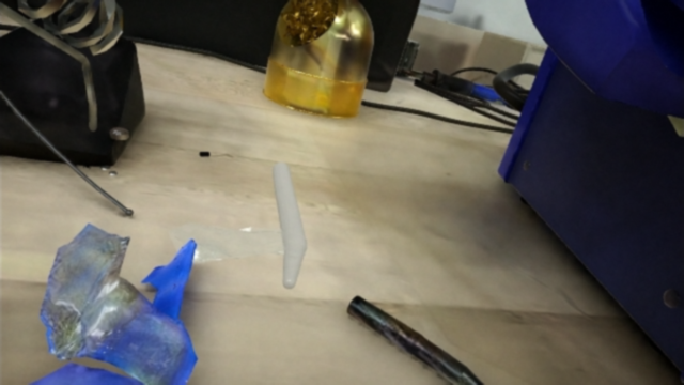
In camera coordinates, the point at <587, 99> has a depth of 18 cm.
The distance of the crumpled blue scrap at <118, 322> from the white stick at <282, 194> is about 8 cm.
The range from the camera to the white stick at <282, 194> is 15 cm.
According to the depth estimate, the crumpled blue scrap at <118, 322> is 7 cm from the camera.
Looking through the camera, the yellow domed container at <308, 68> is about 27 cm away.
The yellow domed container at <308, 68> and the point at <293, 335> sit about 20 cm from each other.
